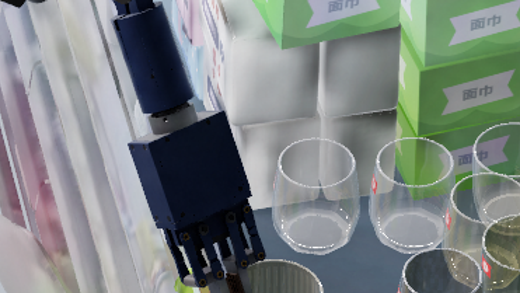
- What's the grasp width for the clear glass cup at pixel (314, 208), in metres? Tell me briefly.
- Edge to edge, the clear glass cup at pixel (314, 208) spans 0.08m.
